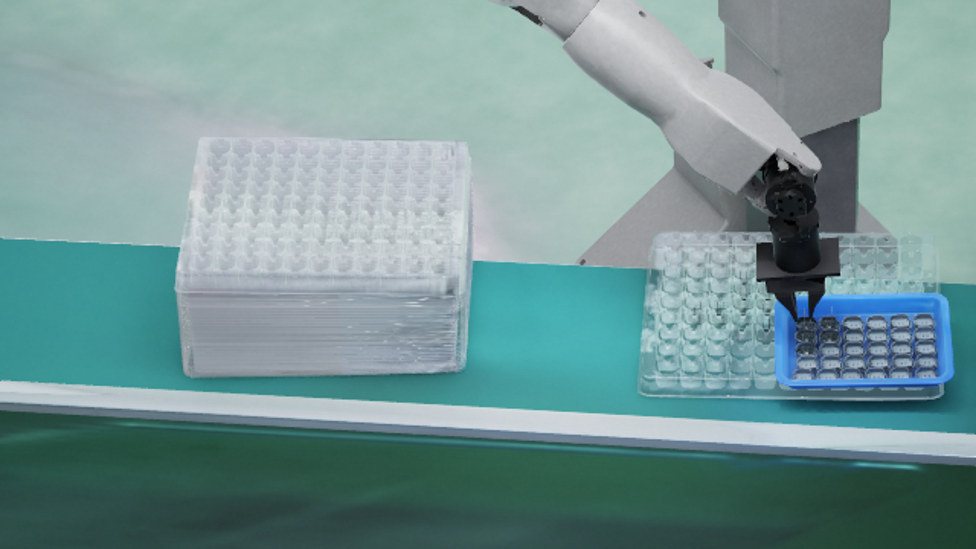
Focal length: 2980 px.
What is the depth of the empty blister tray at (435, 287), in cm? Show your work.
Real size ~ 36.1 cm
Edge pixels: (186, 214), (467, 218)
Size in pixels = sqrt((467 - 186)**2 + (218 - 214)**2) = 281 px
Depth = focal length * real size / size in pixels = 2980 * 36.1 / 281 = 382.8 cm
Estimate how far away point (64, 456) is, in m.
3.740
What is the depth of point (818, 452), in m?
3.654
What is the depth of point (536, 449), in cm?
370.0
